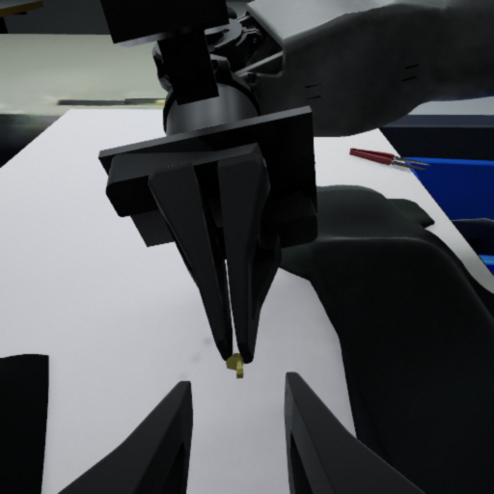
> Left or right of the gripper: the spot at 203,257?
left
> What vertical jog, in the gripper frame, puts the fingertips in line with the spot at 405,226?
61 mm down
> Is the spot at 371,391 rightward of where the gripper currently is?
yes
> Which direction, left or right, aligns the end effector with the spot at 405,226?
right
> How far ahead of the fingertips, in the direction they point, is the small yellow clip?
around 32 mm
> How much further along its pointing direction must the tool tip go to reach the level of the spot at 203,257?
around 54 mm
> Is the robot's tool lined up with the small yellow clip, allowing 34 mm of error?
yes
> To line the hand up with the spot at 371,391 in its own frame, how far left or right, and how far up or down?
82 mm right, then 105 mm down
